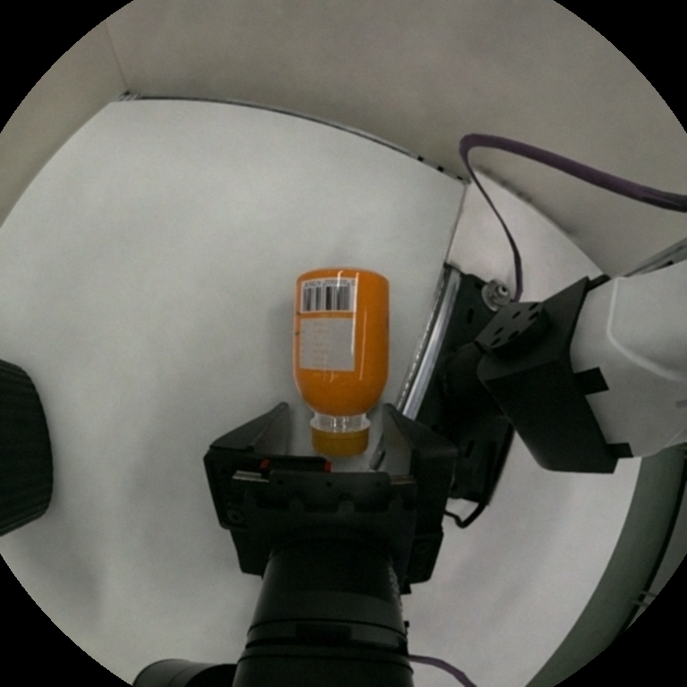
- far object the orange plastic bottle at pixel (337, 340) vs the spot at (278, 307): The spot at (278, 307)
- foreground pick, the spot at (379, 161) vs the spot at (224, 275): The spot at (224, 275)
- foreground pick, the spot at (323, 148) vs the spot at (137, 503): The spot at (137, 503)
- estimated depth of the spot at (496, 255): 0.27 m
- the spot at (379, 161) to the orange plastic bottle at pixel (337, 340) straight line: 0.25 m
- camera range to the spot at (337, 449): 0.17 m
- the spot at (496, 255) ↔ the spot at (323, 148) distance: 0.24 m
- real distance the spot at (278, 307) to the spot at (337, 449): 0.12 m
